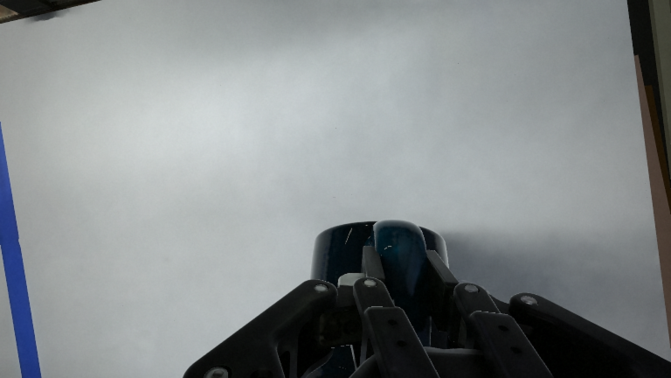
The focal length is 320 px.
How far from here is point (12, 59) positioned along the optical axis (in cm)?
33.3

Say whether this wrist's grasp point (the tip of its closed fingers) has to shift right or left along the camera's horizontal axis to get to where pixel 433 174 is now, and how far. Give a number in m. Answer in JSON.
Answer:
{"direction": "right", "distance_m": 0.057}

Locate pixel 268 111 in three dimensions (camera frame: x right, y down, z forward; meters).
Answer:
(-0.063, -0.073, 0.306)

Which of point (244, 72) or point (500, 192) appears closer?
point (500, 192)

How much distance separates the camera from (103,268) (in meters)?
0.33

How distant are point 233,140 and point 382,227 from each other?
0.20m

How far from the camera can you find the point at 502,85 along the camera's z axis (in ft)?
0.93

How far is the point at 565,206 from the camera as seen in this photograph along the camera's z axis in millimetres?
281

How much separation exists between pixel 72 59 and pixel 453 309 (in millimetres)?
411

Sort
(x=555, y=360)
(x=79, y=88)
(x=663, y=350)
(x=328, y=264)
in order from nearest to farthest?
(x=555, y=360) < (x=328, y=264) < (x=663, y=350) < (x=79, y=88)

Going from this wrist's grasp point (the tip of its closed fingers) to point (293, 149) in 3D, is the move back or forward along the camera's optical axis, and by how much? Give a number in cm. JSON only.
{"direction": "forward", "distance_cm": 13.7}

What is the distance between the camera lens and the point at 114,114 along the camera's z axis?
323mm

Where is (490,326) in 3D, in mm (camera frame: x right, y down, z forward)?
(44, 39, 92)

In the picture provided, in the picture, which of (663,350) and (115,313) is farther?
(115,313)

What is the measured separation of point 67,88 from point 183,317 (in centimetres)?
26.0

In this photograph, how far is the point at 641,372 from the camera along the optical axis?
83 mm

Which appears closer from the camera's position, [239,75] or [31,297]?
[239,75]

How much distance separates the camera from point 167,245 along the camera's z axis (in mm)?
322

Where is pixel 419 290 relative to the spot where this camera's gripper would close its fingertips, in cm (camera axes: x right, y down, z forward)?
(0.6, 0.6, -2.2)

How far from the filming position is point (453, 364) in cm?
8.6

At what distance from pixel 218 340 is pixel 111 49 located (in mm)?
309

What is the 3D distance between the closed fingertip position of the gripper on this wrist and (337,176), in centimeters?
14.7

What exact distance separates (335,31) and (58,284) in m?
0.38

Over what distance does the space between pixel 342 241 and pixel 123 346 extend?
28.9 cm

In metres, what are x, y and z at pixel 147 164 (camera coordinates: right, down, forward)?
(-0.188, -0.024, 0.322)

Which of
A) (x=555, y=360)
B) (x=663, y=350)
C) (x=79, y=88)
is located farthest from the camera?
(x=79, y=88)

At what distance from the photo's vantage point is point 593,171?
277 millimetres
